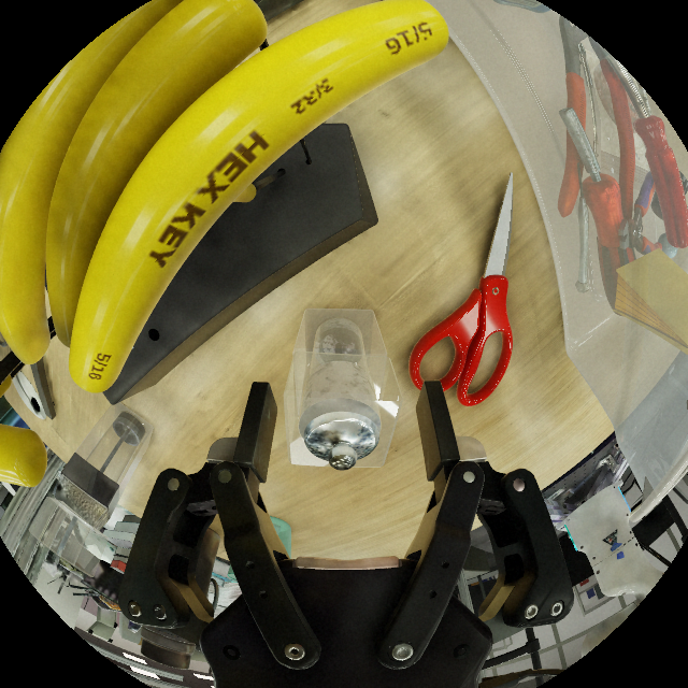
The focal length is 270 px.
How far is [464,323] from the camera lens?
0.148m

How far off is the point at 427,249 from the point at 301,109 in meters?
0.132

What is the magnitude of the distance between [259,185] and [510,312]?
0.536 feet

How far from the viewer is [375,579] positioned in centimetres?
5.4

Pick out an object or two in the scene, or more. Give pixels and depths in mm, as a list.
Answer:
- clear rectangular container (89, 478): 120 mm
- yellow hex key (331, 56): 15 mm
- scissors (486, 303): 142 mm

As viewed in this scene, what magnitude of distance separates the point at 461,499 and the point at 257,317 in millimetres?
138

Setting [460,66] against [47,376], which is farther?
[47,376]

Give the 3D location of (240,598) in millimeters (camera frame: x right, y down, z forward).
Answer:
(-29, 71, 48)

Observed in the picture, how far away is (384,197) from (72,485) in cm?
28.2

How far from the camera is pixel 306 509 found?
0.857ft

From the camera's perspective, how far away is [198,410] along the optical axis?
18.9 cm

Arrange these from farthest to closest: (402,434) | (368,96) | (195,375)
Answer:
(402,434)
(195,375)
(368,96)

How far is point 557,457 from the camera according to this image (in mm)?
248

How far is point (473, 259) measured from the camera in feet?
0.459

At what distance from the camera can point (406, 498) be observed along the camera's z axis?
0.837 ft

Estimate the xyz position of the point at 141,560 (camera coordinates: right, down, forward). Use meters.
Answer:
(-0.062, 0.066, 0.047)

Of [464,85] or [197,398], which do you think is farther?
[197,398]

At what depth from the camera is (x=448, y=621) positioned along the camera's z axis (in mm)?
41
